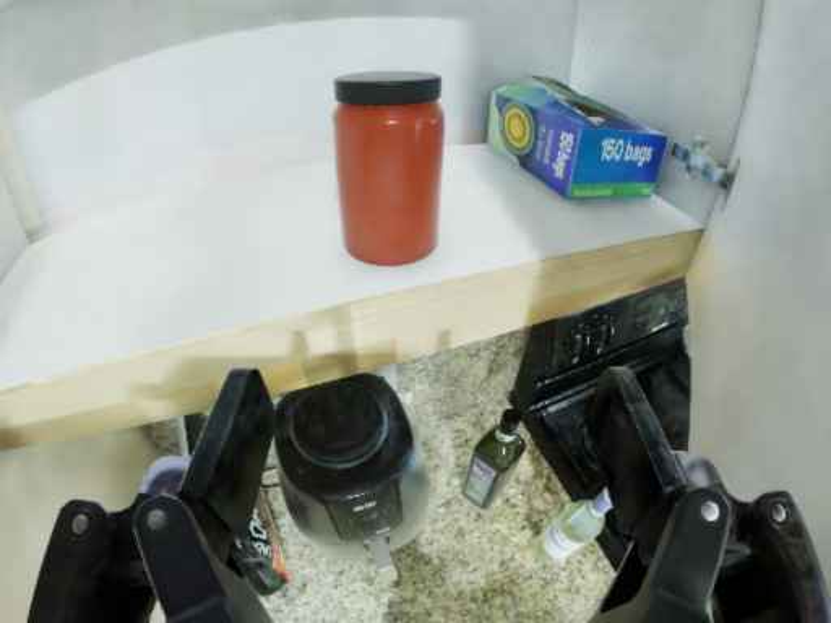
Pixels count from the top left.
The gap between the jaw tips and the air fryer at [362, 476] is about 17.4 in.
Weighing the blue box at [594, 141] against pixel [263, 2], the one closer to the hand is the blue box at [594, 141].
The lateral offset of pixel [325, 304] from the gripper fingertips is 2.3 in left.
Measured left/right from the fingertips, pixel [202, 270] sits 6.5 in left.
The fingertips would draw level with pixel [325, 304] after a forward move of 4.4 in.
